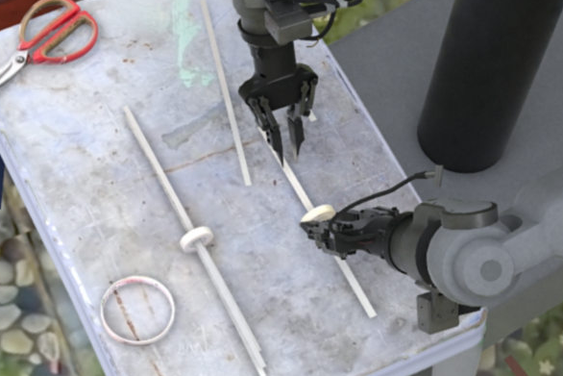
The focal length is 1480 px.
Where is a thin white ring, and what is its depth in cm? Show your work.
Pixel: (146, 341)
Opposite edges: (100, 311), (174, 311)
Size in pixels = 174 - 100 = 74 px
Physical size ~ 9.0 cm
Distance = focal length * physical size / size in pixels = 1480 * 9.0 / 74 = 180.0 cm
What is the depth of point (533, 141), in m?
2.128
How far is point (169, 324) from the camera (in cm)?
175.1
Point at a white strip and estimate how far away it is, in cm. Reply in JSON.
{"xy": [229, 107], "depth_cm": 189.7}
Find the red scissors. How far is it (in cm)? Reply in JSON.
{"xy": [10, 65], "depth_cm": 192.9}
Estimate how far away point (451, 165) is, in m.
2.098
